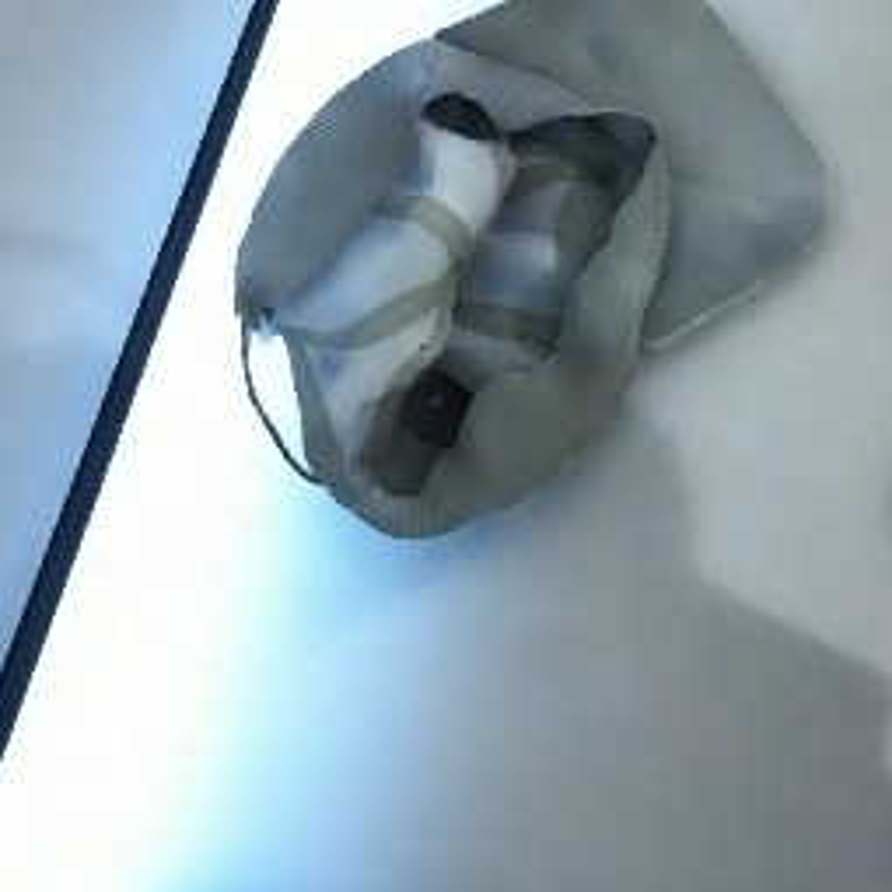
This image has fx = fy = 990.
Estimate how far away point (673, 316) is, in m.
0.402
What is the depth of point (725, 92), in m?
0.440
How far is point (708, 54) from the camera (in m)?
0.444
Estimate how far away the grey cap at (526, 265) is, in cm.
42.4
